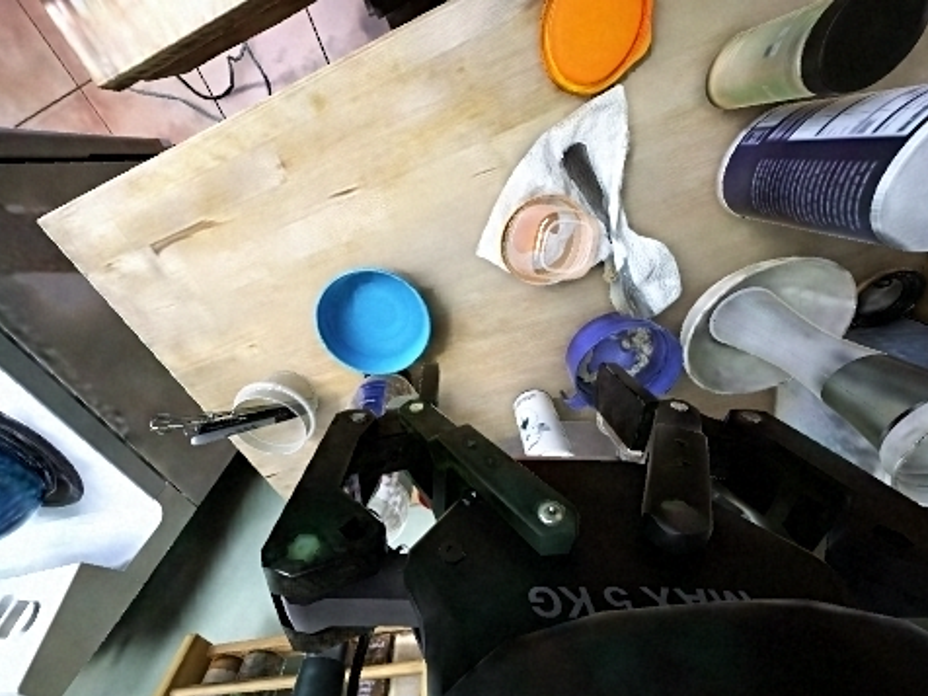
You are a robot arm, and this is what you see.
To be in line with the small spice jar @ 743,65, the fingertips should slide 16.9 cm right.
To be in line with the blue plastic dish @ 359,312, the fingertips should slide 12.5 cm left.
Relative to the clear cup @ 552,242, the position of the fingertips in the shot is lower.
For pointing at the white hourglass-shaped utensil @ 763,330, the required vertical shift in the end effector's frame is down.
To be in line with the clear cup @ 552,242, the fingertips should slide 4.9 cm right.
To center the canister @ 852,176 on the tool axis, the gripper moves 20.7 cm right and 8.9 cm up.
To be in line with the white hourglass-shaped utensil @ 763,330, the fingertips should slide 25.8 cm right.
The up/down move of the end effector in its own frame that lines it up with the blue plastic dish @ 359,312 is 3.3 cm down.
